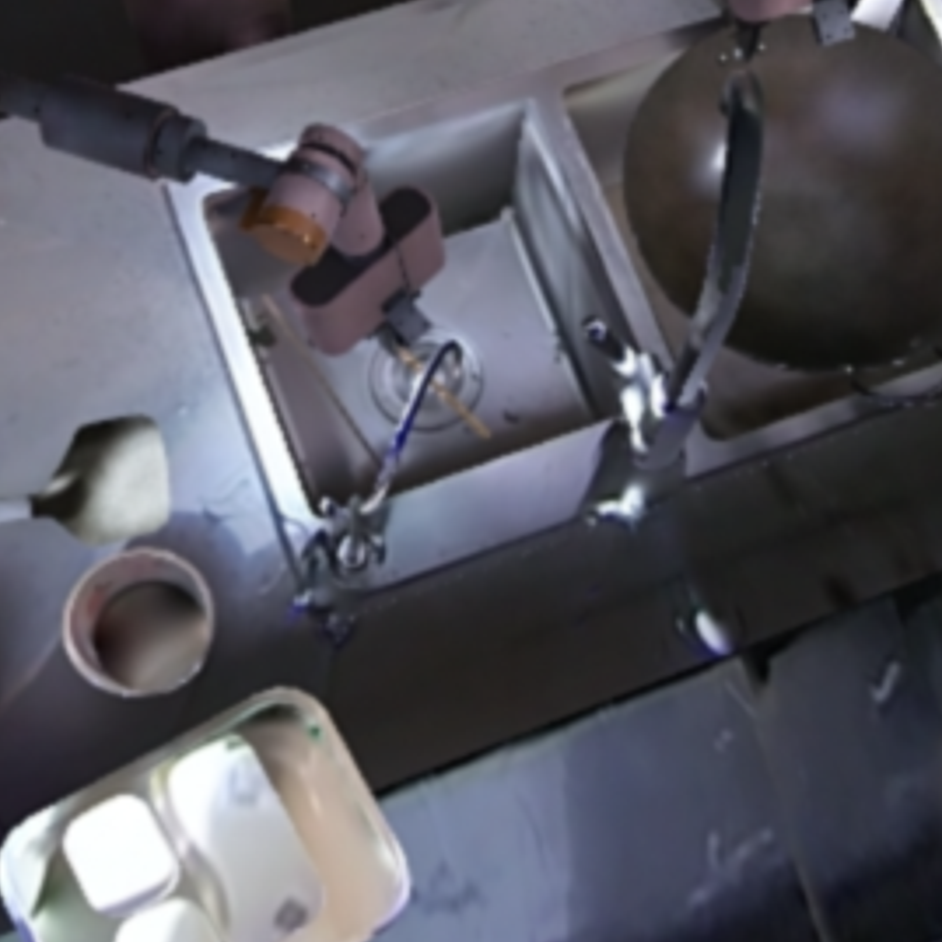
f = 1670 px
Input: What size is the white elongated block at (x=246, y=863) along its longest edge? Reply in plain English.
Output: The longest visible dimension of the white elongated block at (x=246, y=863) is 14.2 centimeters.
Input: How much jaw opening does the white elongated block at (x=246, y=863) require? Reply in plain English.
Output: From the image, the width of the white elongated block at (x=246, y=863) is estimated at 7.3 centimeters.
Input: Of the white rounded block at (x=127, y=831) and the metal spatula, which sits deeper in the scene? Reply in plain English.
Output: Out of the white rounded block at (x=127, y=831) and the metal spatula, the one further from the camera is the metal spatula.
